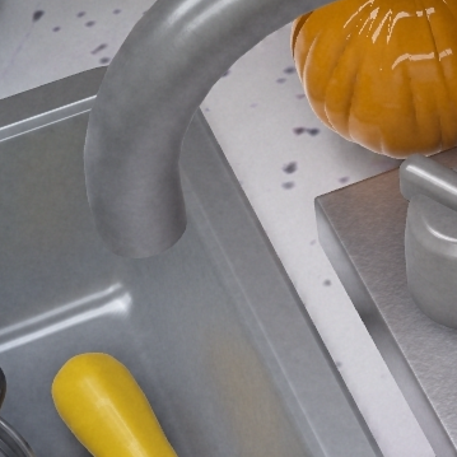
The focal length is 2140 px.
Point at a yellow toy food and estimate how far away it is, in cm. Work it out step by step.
Position in the image: (85, 386)
Edges: (77, 438), (143, 394)
Size in the image = √((143 - 77)² + (438 - 394)²) = 79 px
Physical size ≈ 2.1 cm
Depth = focal length · physical size / size in the image = 2140 · 2.1 / 79 = 56.9 cm
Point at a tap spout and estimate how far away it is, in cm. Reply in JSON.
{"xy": [192, 19], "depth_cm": 35.7}
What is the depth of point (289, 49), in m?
0.600
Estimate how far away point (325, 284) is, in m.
0.542
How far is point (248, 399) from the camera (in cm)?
54.0
